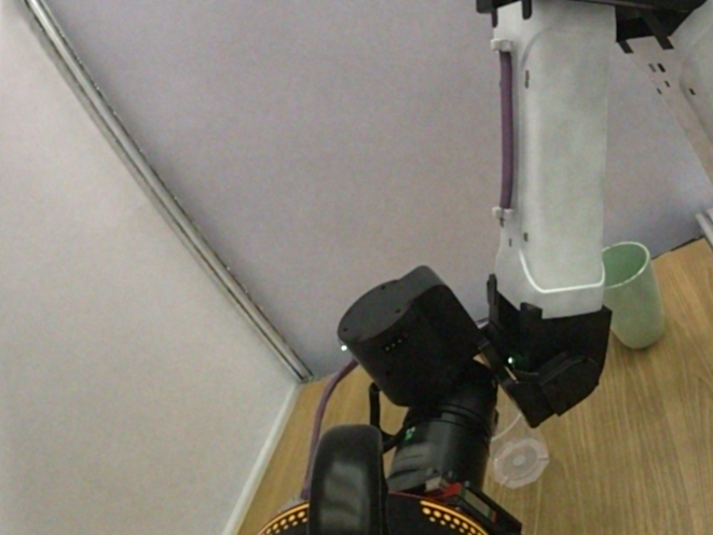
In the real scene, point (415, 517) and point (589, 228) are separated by 0.199 m, point to point.
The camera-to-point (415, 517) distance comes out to 0.170 m.
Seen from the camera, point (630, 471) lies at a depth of 0.437 m.
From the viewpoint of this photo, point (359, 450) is 0.124 m away.
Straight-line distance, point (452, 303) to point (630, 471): 0.297 m.
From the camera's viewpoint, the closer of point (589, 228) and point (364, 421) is point (589, 228).
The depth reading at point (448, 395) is 0.319 m.
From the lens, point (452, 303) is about 0.300 m away.
